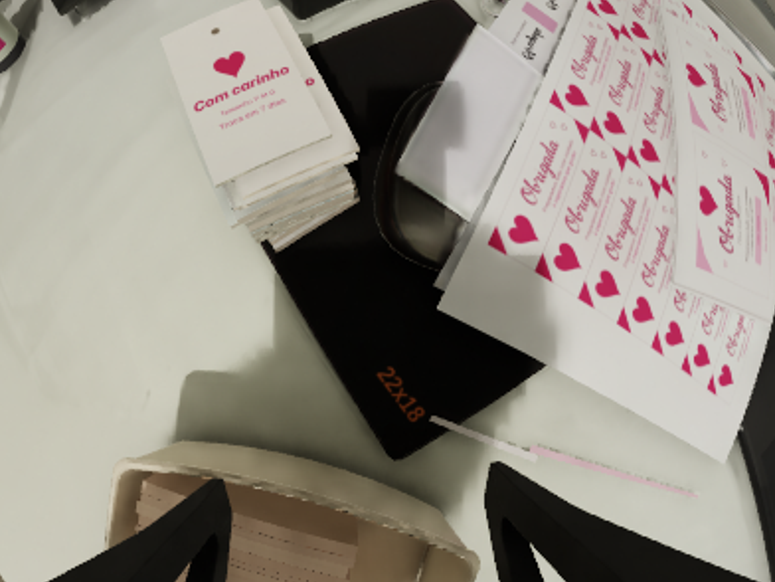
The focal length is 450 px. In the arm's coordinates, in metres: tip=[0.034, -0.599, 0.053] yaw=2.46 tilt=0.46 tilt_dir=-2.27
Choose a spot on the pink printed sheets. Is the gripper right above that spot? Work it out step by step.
Pink printed sheets: at (710, 169)
Spot straight below the gripper: (352, 429)
Error right in the picture ≈ 0.212 m
Error up in the picture ≈ 0.135 m
Picture right, in the arm's axes = (cos(yaw), sin(yaw)) = (cos(2.46), sin(2.46)) = (-0.777, 0.630)
Picture up, in the arm's axes = (-sin(yaw), cos(yaw)) = (-0.630, -0.777)
Move = error right × picture right + error up × picture up = 0.212 × (-0.777, 0.630) + 0.135 × (-0.630, -0.777) = (-0.250, 0.029) m
Target = tip + move = (0.034, -0.599) + (-0.250, 0.029) = (-0.216, -0.570) m
Distance to move = √((-0.250)² + 0.029²) = 0.252 m
Lined up (within 0.02 m)? 0.252 ≥ 0.02, so no
